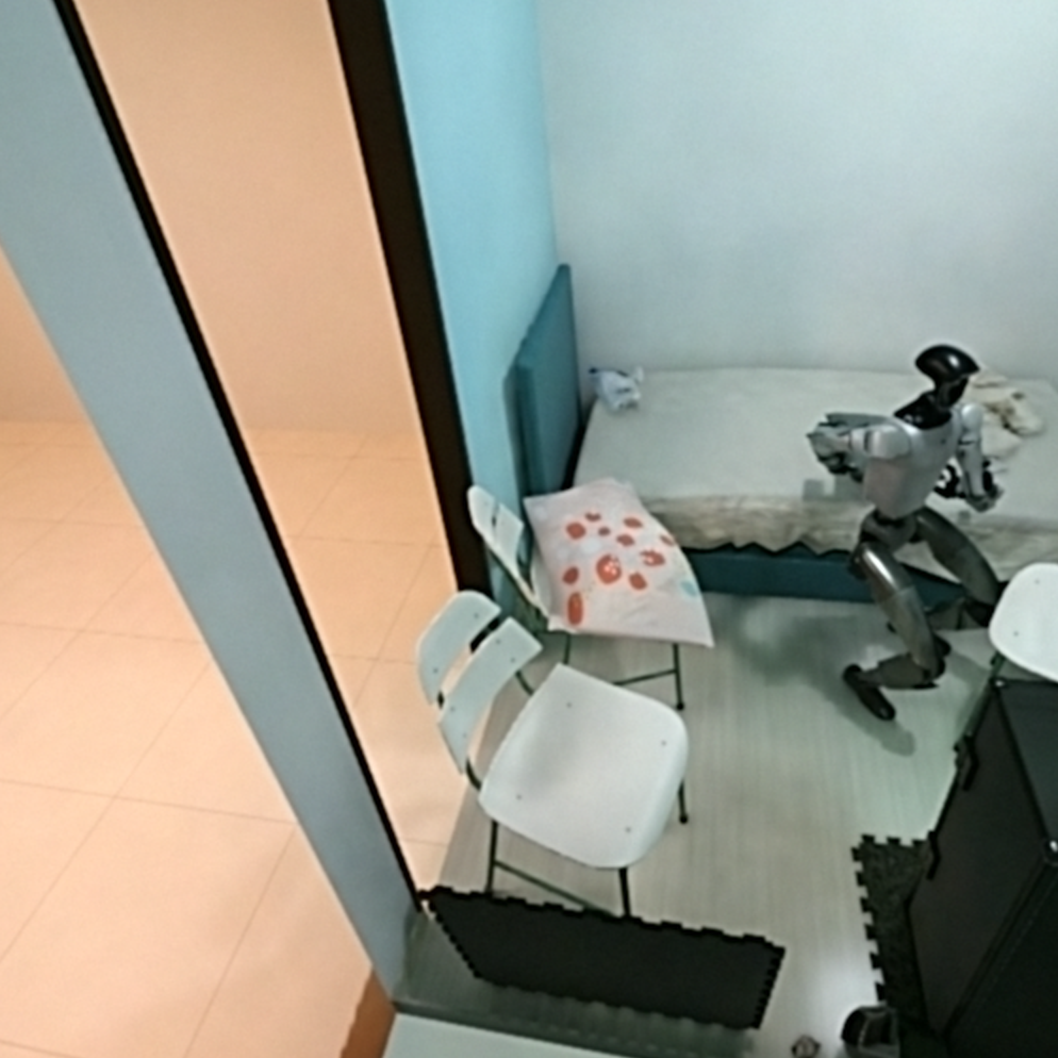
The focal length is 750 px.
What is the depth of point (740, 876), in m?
1.93
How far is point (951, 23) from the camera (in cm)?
242.6
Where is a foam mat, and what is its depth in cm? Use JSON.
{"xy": [883, 868], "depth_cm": 189.9}
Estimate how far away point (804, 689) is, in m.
2.37
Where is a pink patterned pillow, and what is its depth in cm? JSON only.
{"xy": [657, 598], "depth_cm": 202.0}
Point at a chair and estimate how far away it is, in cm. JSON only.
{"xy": [508, 555], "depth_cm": 213.0}
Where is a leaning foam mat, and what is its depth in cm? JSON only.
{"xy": [740, 972], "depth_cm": 135.1}
